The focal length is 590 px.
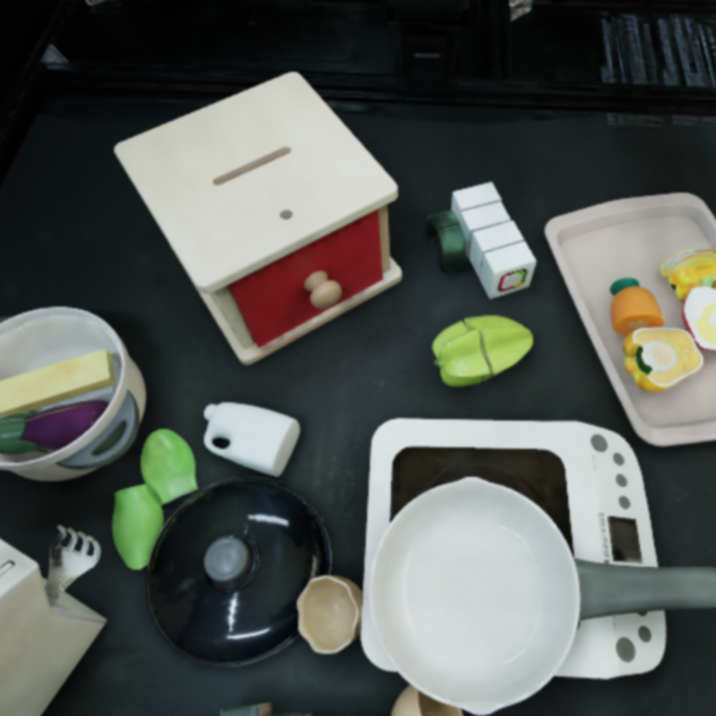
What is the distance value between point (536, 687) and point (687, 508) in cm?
17.8

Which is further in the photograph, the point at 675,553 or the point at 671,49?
the point at 671,49

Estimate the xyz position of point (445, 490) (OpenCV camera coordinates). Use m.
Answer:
(0.053, 0.078, 0.348)

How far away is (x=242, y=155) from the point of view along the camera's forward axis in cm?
42.5

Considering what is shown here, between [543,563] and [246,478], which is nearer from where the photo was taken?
[543,563]

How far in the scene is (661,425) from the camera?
1.358 feet

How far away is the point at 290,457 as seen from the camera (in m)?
0.432

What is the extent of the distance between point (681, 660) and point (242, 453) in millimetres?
308

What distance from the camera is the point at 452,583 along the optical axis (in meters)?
0.347

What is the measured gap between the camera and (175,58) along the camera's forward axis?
2.166 feet

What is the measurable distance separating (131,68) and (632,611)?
0.655 meters

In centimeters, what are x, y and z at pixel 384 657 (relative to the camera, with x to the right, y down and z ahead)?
(1.6, 17.0, 33.6)

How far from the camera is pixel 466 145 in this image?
0.567 meters

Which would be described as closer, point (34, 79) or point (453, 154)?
point (453, 154)

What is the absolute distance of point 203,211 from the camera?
1.322 ft

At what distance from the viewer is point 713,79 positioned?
587 mm

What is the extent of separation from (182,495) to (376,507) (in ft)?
0.468
